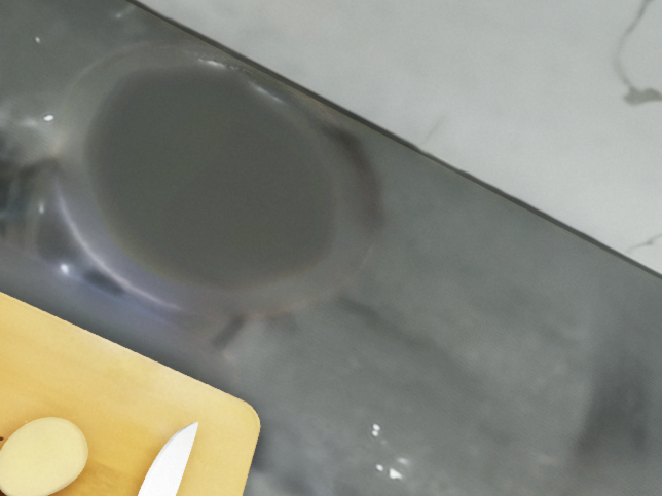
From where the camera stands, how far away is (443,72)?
677mm

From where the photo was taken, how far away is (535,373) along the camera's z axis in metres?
0.652

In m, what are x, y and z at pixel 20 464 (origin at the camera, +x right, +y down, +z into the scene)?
(-0.139, 0.098, 0.444)

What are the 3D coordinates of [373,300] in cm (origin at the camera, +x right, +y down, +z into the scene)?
(2.5, 3.2, 62.7)

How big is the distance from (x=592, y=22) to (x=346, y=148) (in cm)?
17.0

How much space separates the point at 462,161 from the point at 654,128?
123 mm

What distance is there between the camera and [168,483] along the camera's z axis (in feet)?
1.563

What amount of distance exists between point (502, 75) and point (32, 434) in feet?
1.243

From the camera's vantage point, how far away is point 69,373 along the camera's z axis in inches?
19.42

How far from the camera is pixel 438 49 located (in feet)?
2.184

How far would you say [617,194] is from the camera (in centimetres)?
71.7

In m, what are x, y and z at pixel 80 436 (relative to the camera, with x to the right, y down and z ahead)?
(-0.117, 0.089, 0.467)

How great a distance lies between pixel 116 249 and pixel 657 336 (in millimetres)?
380

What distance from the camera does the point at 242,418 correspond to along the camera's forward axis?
20.61 inches

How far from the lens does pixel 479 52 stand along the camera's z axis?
26.05 inches

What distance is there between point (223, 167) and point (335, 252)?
0.087m

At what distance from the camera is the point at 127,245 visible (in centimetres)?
56.8
